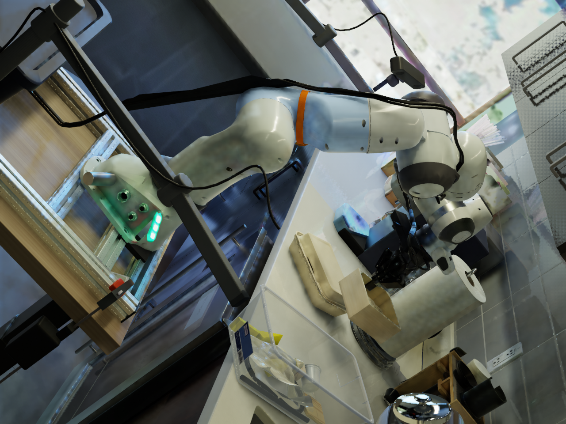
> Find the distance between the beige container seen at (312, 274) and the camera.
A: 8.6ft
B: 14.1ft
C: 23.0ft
A
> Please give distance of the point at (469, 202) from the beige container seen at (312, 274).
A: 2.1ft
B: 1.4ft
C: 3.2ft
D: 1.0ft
B
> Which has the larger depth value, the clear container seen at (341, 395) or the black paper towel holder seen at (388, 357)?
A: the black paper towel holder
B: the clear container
A
